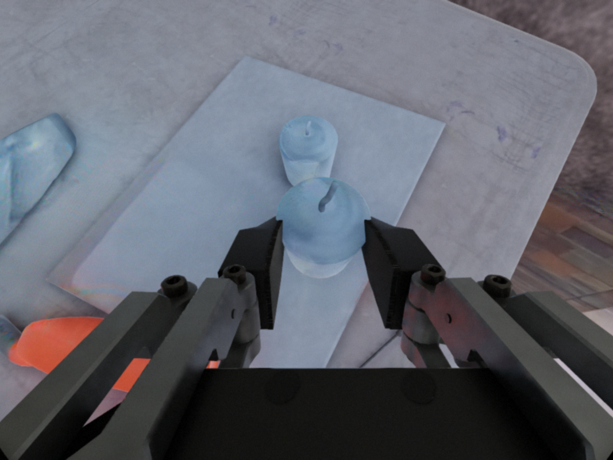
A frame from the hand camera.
camera distance difference point <4, 319> vs point <555, 443> ... 0.150 metres
larger camera distance point <247, 101> or point <312, 241> ... point <247, 101>
dist point <4, 319> to the blue candle at pixel <331, 206> ... 0.223 metres
